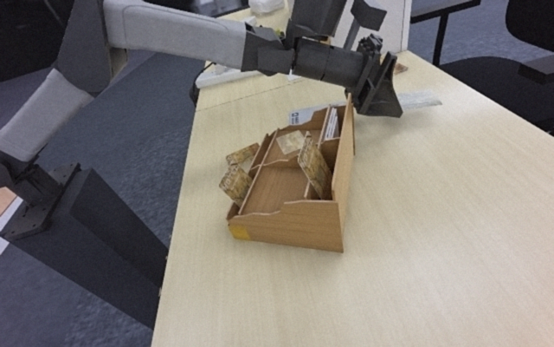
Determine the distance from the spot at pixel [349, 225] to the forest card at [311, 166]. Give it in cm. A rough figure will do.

12 centimeters.

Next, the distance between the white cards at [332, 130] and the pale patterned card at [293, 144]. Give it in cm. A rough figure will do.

8 centimeters.

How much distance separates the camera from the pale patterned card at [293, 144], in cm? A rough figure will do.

43 centimeters.

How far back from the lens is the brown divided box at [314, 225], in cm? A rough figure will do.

31 centimeters.

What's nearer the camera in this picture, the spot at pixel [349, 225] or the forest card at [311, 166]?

The forest card at [311, 166].

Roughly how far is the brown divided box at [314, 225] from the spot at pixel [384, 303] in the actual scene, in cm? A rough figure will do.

11 centimeters.

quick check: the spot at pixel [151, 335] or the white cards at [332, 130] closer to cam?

The white cards at [332, 130].

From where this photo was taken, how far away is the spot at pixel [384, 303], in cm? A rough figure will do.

28 centimeters.

